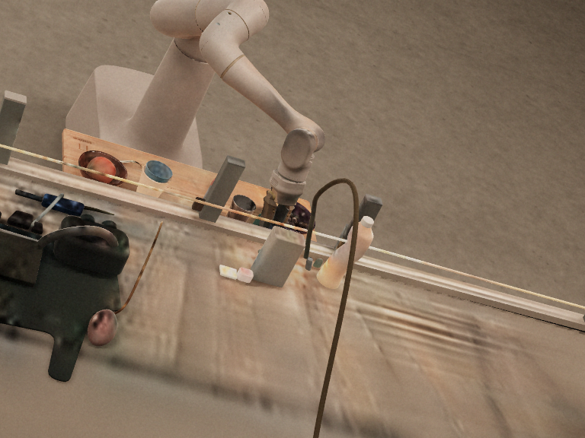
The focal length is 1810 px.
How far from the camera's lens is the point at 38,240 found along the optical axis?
4.234 metres

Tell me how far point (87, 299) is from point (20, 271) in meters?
0.169

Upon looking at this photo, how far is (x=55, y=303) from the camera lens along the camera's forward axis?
4119 millimetres

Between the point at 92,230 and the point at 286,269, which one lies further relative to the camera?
the point at 286,269

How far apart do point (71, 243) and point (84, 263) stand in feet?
0.208

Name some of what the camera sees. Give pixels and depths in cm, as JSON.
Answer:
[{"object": "dark rectangular panel", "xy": [11, 255], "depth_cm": 416.3}, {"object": "grey rectangular box", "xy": [275, 254], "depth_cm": 447.8}]

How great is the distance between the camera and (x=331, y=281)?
182.19 inches

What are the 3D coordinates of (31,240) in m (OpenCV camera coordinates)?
(-0.610, 0.051, 4.237)

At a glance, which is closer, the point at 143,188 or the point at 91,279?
the point at 91,279

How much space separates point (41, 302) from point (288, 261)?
27.08 inches

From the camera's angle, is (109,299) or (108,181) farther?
(108,181)

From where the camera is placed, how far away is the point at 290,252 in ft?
14.693

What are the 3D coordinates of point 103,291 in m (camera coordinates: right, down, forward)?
(-0.440, 0.170, 4.227)

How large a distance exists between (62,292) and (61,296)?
14 mm

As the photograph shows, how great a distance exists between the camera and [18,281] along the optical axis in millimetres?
4110

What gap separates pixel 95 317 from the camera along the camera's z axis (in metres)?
4.112

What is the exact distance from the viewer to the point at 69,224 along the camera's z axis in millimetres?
4248

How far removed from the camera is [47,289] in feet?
13.601
